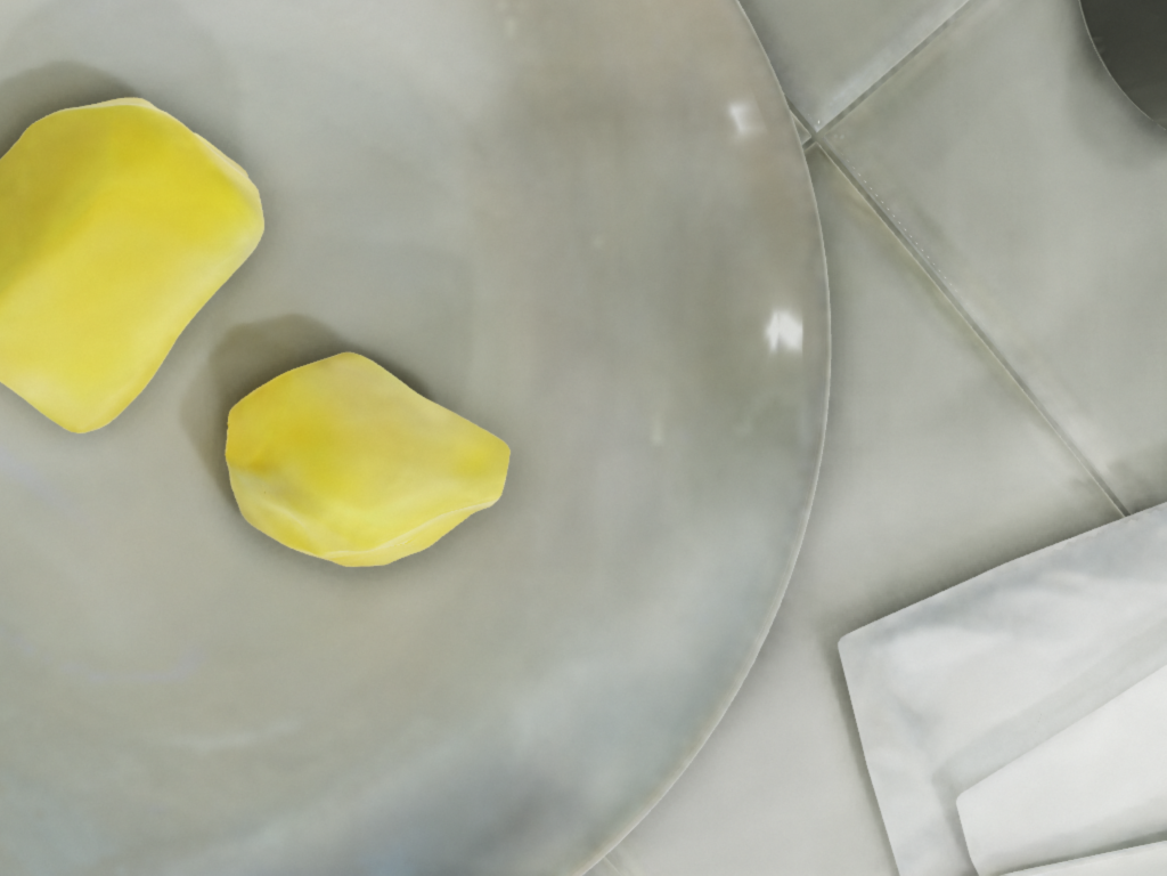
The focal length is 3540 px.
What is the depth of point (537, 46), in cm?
61.8
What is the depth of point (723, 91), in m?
0.610
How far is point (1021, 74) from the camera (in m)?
0.650
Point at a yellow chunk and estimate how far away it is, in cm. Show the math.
Location: (361, 477)
Opposite edges: (241, 400), (452, 528)
Size in pixels = sqrt((452 - 241)**2 + (528 - 400)**2) = 247 px
Real size ~ 4.1 cm
Distance from the camera = focal length * real size / size in pixels = 3540 * 4.1 / 247 = 58.8 cm
